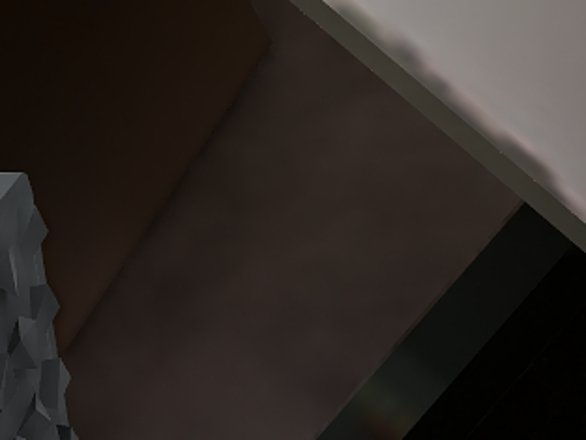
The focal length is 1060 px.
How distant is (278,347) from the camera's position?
85.9cm

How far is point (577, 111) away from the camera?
0.106m

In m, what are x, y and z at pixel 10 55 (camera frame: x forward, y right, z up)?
(0.459, -0.120, 0.070)

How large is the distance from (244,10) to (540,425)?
39.1 cm

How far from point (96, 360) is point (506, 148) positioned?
31.37 inches

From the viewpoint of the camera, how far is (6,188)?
63 mm

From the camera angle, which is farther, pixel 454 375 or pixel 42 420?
pixel 454 375

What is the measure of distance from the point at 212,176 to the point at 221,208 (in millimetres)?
27

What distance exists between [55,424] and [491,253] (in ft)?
0.674

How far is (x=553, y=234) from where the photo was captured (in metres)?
0.264

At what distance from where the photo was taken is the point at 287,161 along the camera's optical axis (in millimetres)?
865

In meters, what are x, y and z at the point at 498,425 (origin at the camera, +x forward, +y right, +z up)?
(0.474, 0.092, -0.092)

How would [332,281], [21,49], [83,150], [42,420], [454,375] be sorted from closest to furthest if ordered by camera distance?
1. [42,420]
2. [454,375]
3. [21,49]
4. [83,150]
5. [332,281]

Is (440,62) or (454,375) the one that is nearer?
(440,62)

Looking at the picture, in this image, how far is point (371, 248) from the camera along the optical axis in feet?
2.807

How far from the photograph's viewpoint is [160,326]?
87.0 cm

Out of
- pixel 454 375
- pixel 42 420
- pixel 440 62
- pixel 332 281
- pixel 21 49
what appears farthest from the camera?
pixel 332 281

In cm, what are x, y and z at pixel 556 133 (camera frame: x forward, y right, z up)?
(10.6, 2.7, 0.9)

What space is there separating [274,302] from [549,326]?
39.4 cm

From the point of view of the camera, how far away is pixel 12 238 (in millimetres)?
62

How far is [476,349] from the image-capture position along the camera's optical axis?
0.265 meters

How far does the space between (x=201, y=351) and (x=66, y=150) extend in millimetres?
313

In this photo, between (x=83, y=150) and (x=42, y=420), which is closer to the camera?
(x=42, y=420)
